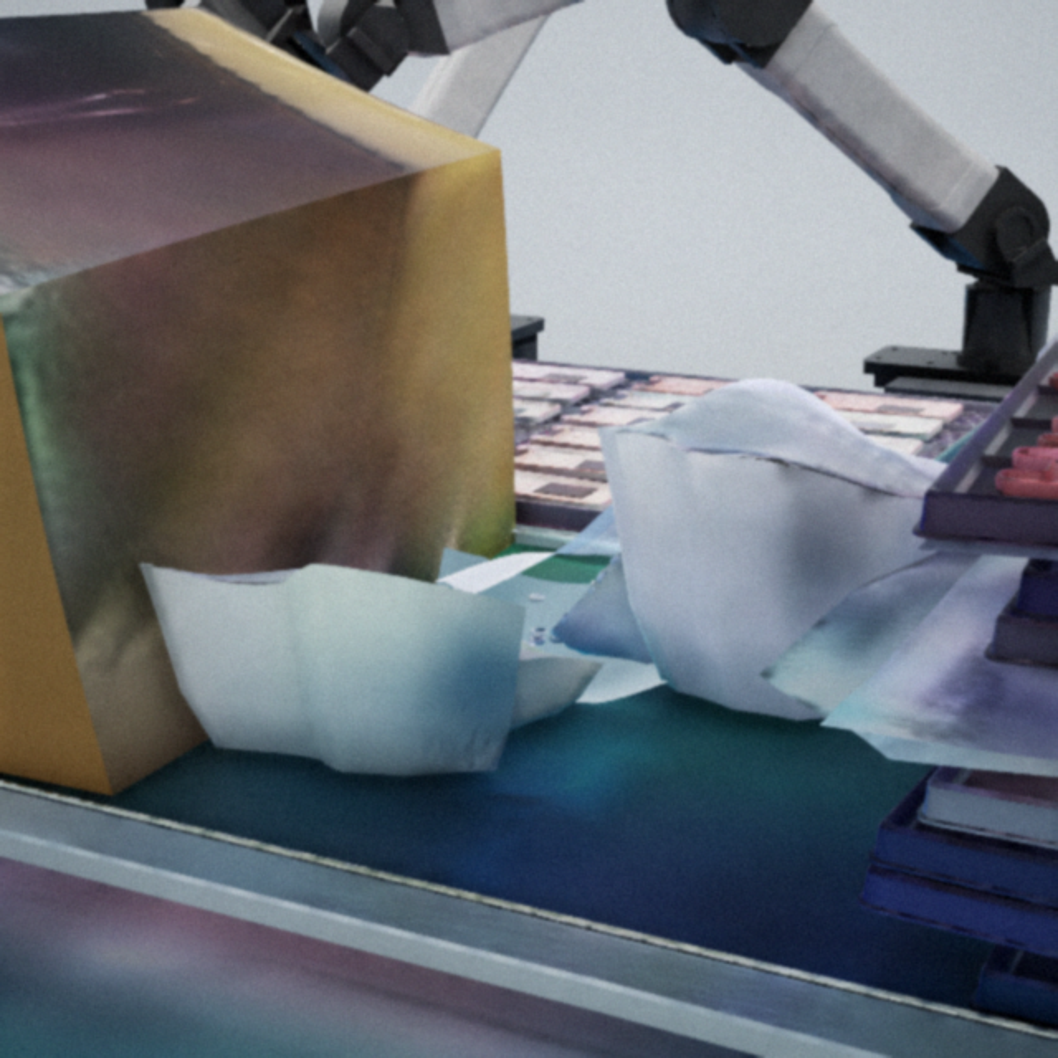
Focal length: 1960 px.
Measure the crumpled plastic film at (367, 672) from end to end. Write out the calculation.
True size ≈ 17.2 cm
Edges: (163, 639), (566, 706)
Size in pixels = √((566 − 163)² + (706 − 639)²) = 409 px
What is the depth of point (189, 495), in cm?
79.8
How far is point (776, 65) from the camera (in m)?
1.311
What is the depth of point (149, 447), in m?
0.774
